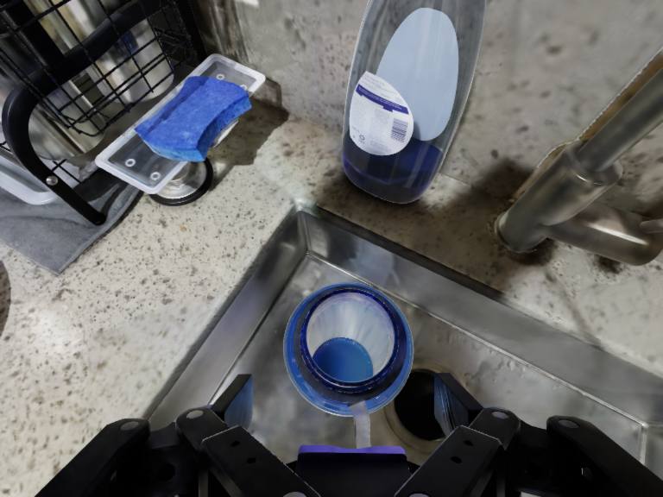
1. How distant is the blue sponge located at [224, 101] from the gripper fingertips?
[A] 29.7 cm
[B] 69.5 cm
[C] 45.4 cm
[A] 29.7 cm
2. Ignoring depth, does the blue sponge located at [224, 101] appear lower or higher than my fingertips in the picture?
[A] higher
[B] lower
[A] higher
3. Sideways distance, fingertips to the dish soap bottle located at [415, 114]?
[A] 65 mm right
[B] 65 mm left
[A] 65 mm right
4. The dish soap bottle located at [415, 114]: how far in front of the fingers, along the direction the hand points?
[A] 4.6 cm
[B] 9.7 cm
[B] 9.7 cm
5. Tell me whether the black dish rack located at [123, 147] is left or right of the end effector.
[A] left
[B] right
[A] left
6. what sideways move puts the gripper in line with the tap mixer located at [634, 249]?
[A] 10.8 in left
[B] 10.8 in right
[B] 10.8 in right
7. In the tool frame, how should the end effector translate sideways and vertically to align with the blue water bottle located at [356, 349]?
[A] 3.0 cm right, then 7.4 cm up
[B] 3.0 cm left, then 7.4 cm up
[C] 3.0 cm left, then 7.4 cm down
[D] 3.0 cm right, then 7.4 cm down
[D] 3.0 cm right, then 7.4 cm down
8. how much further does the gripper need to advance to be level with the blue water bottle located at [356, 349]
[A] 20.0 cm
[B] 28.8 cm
[B] 28.8 cm
